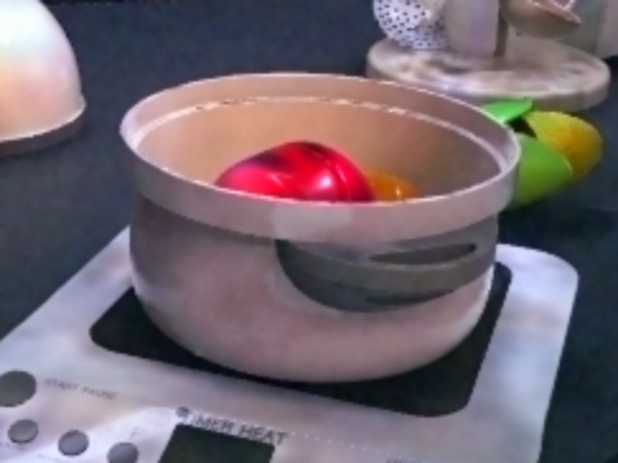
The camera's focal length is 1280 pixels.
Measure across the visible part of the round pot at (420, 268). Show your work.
Real span ~ 10.2 cm
Edge pixels: (129, 227), (498, 227)
Apparent span = 498 - 129 = 369 px
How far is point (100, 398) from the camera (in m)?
0.352
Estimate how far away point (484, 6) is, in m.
0.703
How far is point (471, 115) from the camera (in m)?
0.397
